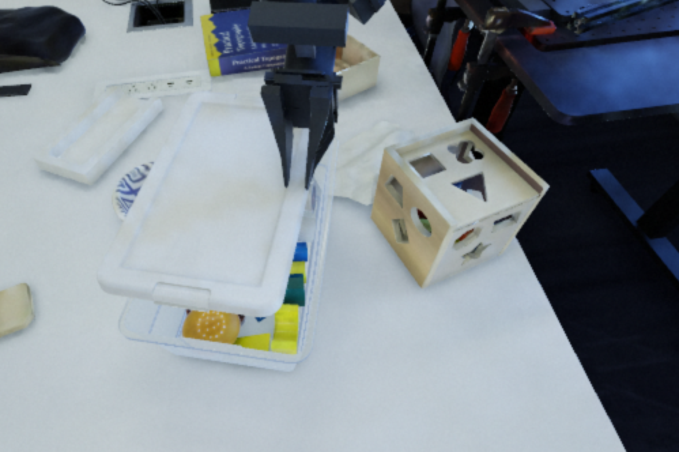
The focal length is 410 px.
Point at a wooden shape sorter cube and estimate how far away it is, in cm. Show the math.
Pixel: (501, 214)
Edges: (387, 240), (511, 152)
Apparent span = √((511 - 387)² + (240 - 152)²) = 152 px
True span ≈ 19.4 cm
Depth = focal length · true span / apparent span = 410 · 19.4 / 152 = 52.3 cm
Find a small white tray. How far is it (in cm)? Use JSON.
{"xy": [74, 161], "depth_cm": 71.2}
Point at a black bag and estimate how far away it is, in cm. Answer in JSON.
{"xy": [22, 31], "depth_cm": 90.1}
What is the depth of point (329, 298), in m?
0.555
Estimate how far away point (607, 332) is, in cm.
129.5
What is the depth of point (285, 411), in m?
0.471
